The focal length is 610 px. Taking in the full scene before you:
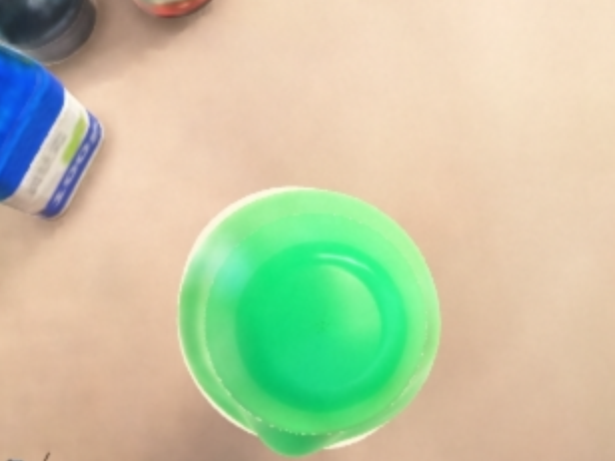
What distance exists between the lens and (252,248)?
87 millimetres

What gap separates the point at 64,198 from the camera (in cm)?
29.9

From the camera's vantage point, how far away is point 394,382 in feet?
0.268

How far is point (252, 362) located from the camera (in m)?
0.077

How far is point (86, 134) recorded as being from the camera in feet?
0.950

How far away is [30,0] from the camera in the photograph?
0.935 ft

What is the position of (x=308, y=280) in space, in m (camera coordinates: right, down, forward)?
(0.000, 0.006, 0.077)

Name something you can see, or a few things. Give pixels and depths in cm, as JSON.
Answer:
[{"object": "low black jar", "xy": [22, 12], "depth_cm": 28.5}]

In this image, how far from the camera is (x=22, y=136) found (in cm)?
23.5

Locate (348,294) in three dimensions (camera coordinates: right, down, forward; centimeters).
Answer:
(0.5, 0.8, 7.7)

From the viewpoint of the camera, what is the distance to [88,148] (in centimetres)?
29.9
